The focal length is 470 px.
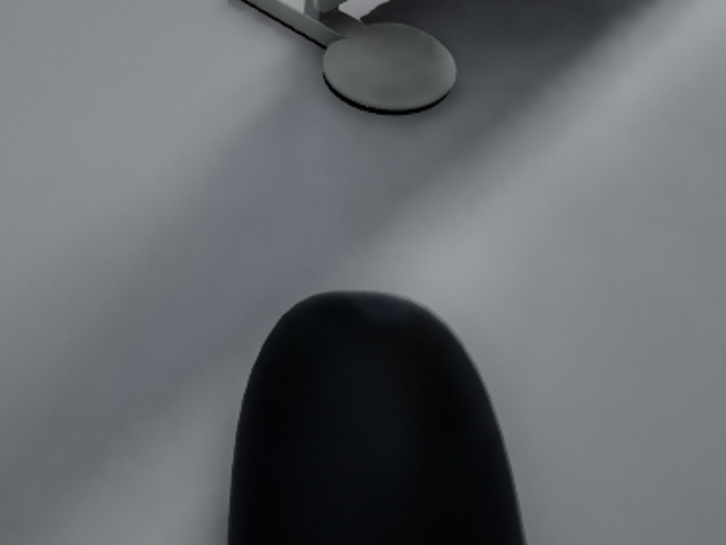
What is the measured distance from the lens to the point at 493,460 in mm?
82

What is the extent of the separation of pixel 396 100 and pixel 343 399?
0.427 ft

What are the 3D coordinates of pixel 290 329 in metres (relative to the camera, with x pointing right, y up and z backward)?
(-0.014, -0.012, -0.091)

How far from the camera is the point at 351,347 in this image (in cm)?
8.5

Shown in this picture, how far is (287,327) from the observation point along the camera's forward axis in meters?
0.092

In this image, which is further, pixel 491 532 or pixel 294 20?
pixel 294 20

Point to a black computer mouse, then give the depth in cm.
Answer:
[394,503], 7.1 cm

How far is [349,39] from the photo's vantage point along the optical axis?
0.618 ft

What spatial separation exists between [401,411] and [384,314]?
2.0 cm

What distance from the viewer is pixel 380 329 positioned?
89 mm

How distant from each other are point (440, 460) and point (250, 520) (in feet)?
0.109

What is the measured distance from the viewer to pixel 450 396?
83 mm

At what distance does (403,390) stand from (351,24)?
16.3 centimetres

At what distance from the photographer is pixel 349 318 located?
9.0cm

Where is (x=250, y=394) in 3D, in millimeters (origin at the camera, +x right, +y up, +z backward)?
(-22, -24, -88)

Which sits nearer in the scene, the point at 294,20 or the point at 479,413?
the point at 479,413

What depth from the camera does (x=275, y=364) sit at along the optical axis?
86mm
